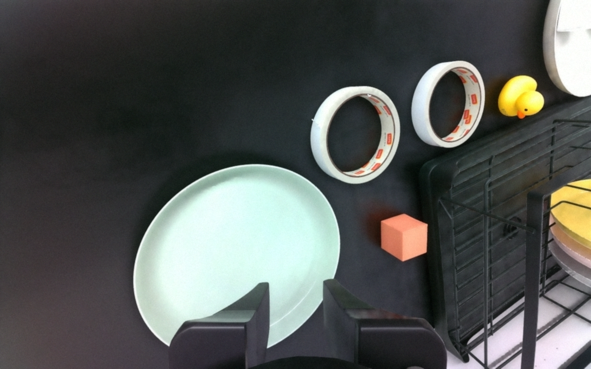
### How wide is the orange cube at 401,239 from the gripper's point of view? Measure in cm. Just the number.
4.9

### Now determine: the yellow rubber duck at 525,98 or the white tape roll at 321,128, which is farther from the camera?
yellow rubber duck

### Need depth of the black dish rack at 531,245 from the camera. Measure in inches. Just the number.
11.0

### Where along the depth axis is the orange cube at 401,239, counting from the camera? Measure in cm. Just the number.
33.6

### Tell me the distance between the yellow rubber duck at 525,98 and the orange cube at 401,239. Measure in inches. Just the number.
8.8

